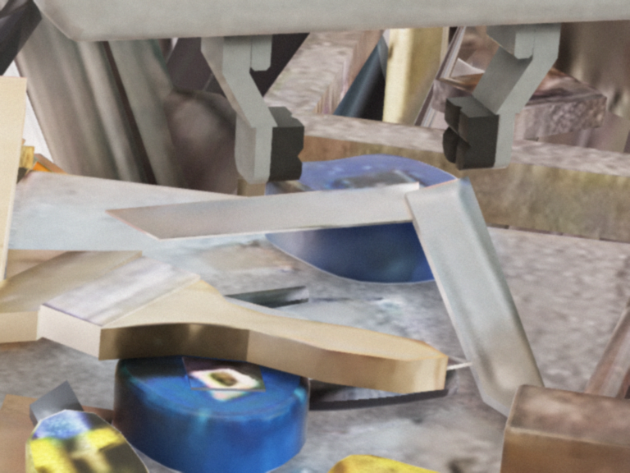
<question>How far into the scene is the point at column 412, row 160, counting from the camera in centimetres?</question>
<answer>106.1 cm</answer>
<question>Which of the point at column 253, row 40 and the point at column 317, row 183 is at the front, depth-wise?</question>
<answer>the point at column 253, row 40</answer>
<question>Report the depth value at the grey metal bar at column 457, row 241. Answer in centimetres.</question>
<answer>97.8 cm</answer>
